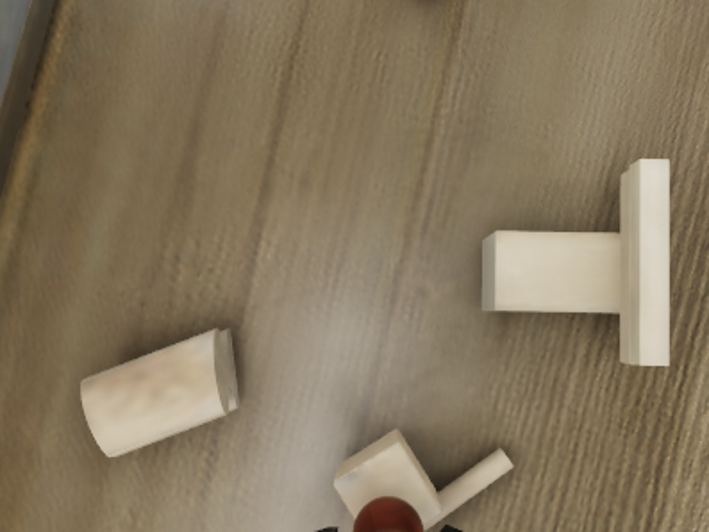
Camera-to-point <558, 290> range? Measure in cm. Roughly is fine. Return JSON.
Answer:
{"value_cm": 22}
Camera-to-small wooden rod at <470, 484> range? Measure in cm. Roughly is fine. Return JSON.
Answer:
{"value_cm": 24}
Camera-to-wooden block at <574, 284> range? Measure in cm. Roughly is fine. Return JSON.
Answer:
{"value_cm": 22}
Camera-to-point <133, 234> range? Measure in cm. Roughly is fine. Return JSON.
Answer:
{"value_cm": 26}
